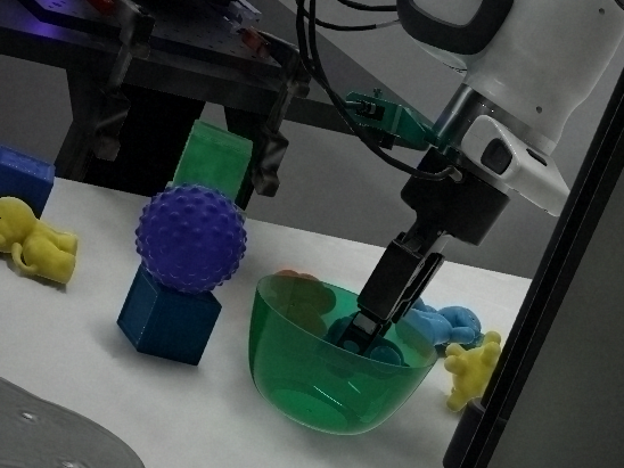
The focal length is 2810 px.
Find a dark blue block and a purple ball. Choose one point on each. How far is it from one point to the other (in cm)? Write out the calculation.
Dark blue block: at (181, 337), depth ≈ 218.0 cm
Purple ball: at (187, 226), depth ≈ 213.3 cm
Difference in the image plane ≈ 8.6 cm
Depth difference = 218.0 - 213.3 = 4.7 cm
Total distance = √(difference in the image plane² + depth difference²) = √(8.6² + 4.7²) = 9.8 cm
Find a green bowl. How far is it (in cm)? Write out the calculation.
Pixel: (355, 384)
Edges: (250, 318), (406, 399)
Apparent size = √((406 - 250)² + (399 - 318)²) = 176 px
Real size ≈ 13.5 cm
Depth = focal length × real size / apparent size = 2810 × 13.5 / 176 = 215.5 cm
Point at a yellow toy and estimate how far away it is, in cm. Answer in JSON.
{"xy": [59, 263], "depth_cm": 222.8}
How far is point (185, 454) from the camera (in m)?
2.01
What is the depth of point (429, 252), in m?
2.15
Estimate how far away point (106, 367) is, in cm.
211.4
